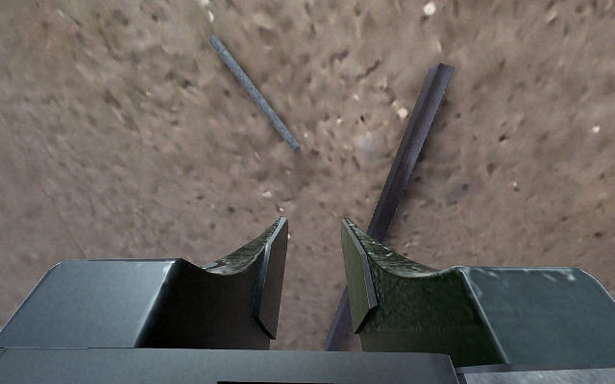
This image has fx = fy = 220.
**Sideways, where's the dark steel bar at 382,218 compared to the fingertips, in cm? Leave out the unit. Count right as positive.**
+9

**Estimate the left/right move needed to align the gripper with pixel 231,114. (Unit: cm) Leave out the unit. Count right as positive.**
-10

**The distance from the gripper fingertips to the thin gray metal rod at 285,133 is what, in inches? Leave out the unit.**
6

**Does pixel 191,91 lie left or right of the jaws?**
left

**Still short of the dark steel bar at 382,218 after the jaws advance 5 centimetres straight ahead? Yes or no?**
Yes

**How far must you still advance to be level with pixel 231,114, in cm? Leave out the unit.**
17

